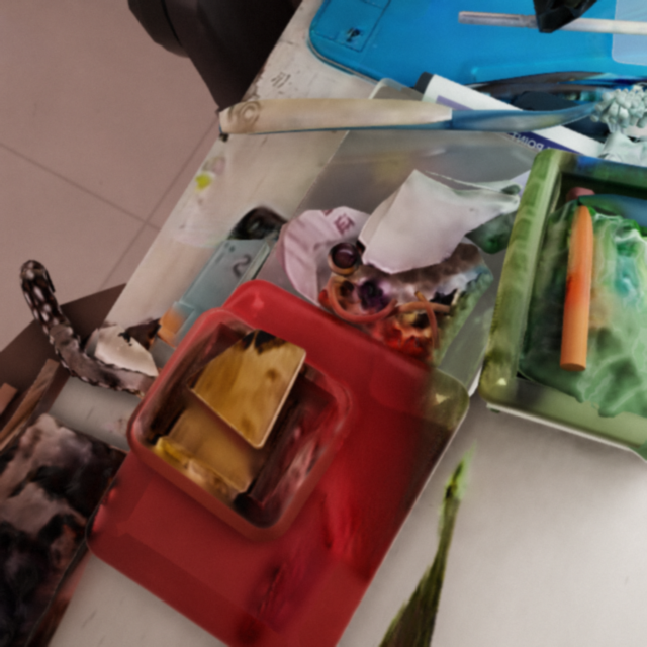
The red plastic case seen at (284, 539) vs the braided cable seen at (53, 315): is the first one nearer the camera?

yes

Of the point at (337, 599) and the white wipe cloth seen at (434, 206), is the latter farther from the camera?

yes

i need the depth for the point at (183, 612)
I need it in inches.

9.2

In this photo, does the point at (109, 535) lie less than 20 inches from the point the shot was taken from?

yes

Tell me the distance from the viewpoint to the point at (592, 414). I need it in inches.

8.7

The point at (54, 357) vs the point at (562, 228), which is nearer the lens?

point at (562, 228)

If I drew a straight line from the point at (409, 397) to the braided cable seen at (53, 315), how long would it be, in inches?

6.3

